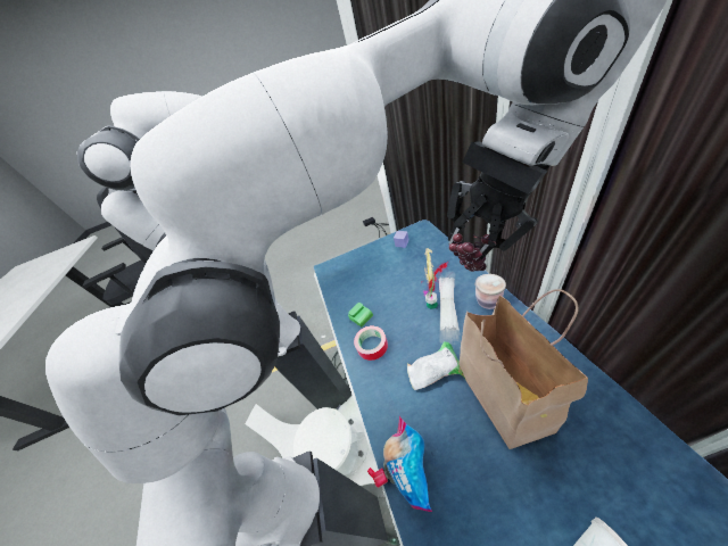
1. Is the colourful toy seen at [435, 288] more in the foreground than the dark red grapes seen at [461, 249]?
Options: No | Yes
No
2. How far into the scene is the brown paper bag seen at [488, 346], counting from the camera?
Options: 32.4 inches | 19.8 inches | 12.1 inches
19.8 inches
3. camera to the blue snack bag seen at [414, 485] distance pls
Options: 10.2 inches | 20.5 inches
20.5 inches
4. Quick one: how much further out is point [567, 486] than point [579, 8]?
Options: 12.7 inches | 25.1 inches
12.7 inches
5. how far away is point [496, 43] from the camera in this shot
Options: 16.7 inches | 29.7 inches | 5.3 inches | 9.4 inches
9.4 inches
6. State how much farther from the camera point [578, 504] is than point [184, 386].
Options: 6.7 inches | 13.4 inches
13.4 inches
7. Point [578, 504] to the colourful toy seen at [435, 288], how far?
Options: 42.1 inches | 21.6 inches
21.6 inches
